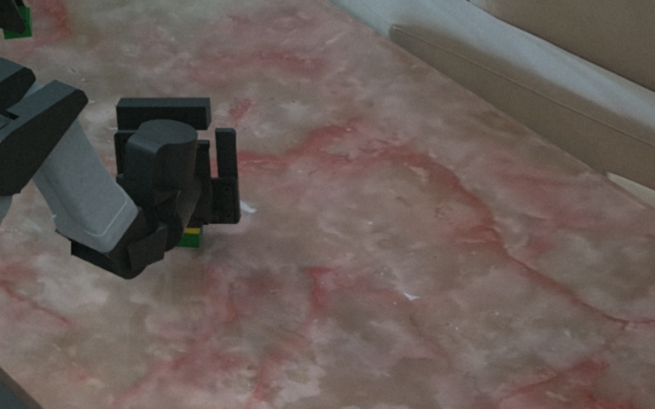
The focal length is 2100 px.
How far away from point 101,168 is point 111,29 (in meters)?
0.750

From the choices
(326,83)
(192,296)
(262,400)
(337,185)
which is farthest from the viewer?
(326,83)

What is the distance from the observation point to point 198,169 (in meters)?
2.119

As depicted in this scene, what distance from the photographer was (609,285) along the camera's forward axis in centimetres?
220.8

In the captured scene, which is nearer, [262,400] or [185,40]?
[262,400]

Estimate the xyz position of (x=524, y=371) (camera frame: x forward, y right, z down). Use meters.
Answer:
(2.092, 0.197, 0.167)

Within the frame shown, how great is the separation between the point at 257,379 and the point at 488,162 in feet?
1.513

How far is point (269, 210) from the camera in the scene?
7.591 feet

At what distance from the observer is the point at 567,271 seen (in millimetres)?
2228

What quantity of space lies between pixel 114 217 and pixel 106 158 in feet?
1.520

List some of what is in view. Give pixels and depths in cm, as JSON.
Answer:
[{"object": "green toy brick", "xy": [25, 10], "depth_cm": 243.6}]

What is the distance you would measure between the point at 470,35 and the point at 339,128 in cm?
19.0

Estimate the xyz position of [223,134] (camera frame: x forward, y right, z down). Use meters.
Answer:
(2.126, -0.106, -0.071)

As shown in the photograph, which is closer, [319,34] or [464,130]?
[464,130]

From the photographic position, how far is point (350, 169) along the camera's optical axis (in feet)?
7.806

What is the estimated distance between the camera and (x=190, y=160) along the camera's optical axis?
2.016m

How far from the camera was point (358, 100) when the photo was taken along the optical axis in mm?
2498

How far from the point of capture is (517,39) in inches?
94.01
